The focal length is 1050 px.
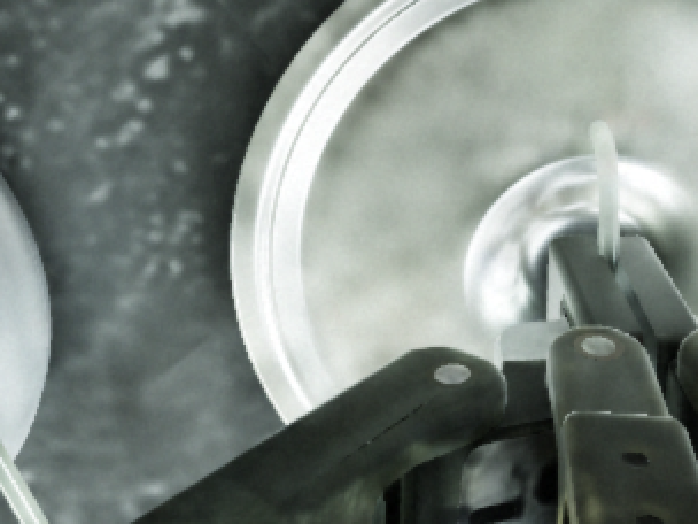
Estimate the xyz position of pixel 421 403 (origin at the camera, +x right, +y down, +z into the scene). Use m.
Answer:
(0.008, 0.015, 0.116)

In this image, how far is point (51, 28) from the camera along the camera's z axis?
17.7 cm

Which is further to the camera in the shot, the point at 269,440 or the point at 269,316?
the point at 269,316

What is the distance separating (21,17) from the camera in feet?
0.58

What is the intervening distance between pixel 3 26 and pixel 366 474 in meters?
0.11

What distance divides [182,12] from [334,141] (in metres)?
0.03

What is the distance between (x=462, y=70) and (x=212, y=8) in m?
0.04

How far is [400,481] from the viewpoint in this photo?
0.430 feet

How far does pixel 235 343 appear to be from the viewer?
0.654ft

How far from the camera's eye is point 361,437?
0.11 meters

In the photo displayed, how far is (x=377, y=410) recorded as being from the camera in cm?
11.5

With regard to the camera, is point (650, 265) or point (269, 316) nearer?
point (650, 265)

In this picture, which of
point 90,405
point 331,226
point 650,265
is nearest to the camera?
point 650,265

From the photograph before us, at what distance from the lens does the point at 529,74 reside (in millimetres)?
164

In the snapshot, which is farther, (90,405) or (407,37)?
(90,405)

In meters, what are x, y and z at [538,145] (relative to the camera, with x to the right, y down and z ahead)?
(0.030, -0.018, 0.165)

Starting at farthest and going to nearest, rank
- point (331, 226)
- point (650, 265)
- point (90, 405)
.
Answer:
point (90, 405) > point (331, 226) > point (650, 265)

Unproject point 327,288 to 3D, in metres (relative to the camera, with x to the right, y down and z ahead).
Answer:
(-0.004, 0.005, 0.183)

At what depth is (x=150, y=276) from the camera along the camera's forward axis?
19.4cm

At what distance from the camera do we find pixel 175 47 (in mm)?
177

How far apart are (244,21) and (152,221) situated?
1.59 inches

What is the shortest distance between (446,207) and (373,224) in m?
0.01
